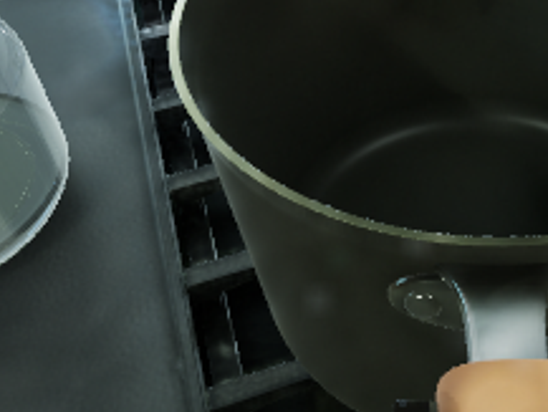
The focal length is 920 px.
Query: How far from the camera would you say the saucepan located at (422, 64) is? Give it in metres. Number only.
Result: 0.35
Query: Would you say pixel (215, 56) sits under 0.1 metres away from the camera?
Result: no
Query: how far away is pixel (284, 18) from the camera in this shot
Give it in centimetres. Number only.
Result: 31
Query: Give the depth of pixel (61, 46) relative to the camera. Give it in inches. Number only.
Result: 21
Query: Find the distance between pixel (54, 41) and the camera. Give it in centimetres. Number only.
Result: 54
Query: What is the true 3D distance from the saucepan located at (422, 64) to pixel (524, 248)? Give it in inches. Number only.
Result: 7
